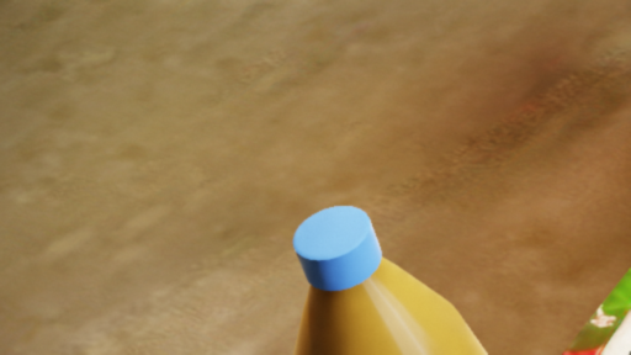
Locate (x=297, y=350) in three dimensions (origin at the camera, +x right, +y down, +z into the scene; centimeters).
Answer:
(-0.7, 6.9, 70.5)

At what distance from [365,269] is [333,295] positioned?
17 mm

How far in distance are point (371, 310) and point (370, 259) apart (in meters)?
0.020

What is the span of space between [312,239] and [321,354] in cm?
4.7

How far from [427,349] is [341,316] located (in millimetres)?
37

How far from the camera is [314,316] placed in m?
0.686

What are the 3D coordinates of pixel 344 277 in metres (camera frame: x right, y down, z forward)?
(0.011, 0.038, 0.668)

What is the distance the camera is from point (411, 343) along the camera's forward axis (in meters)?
0.682

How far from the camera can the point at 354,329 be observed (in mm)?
677

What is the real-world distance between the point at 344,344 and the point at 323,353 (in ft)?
0.036

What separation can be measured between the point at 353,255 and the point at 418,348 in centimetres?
4.9

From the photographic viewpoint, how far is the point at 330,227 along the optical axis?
675 mm

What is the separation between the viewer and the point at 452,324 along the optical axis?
700mm

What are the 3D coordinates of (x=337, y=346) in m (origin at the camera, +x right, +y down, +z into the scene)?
(0.008, 0.065, 0.681)

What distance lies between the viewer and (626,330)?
38.93 inches

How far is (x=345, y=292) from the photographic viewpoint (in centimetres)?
67.5

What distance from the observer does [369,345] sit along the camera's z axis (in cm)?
67.8

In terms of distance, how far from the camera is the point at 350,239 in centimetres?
66.6
